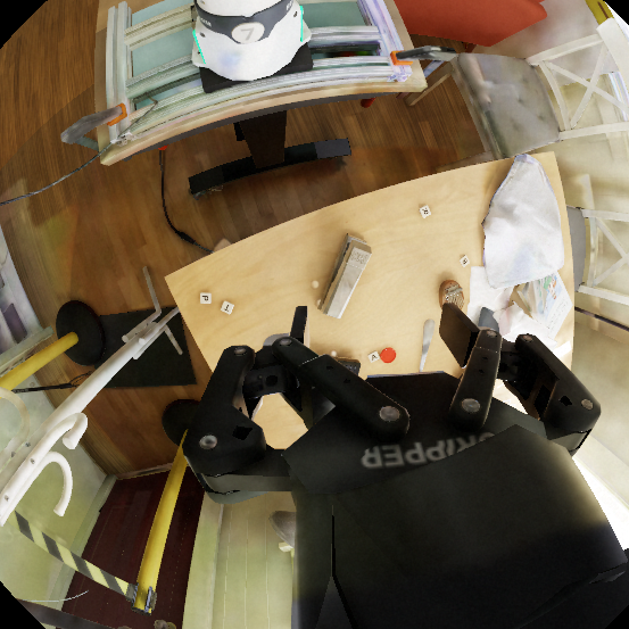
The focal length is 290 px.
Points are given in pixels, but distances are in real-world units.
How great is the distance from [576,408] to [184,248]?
1284mm

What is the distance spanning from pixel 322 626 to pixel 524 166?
2.258 feet

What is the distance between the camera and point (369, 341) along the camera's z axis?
1.730 feet

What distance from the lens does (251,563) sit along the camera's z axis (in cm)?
75.1

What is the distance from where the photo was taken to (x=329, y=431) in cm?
7.8

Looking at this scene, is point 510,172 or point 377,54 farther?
point 510,172

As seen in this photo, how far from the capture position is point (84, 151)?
0.921 m

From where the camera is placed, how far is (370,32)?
32.4 cm

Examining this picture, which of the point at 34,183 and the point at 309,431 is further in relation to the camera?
the point at 34,183

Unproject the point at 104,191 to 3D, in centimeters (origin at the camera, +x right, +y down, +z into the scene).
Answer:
(-97.0, -56.0, 100.1)

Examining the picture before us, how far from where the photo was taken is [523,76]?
592 mm

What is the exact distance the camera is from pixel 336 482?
0.201ft

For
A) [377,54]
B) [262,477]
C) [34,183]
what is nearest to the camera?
[262,477]

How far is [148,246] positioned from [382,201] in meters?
1.073

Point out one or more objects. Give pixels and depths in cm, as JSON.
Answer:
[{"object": "long grey box", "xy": [341, 286], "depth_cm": 44.1}, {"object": "white coat stand", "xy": [35, 447], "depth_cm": 25.1}, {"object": "barrier post", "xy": [182, 418], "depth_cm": 131.0}]

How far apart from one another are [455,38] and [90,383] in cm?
170.7

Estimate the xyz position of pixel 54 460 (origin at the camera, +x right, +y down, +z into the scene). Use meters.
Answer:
(-0.448, 0.246, 0.307)

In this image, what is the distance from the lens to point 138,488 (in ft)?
4.296
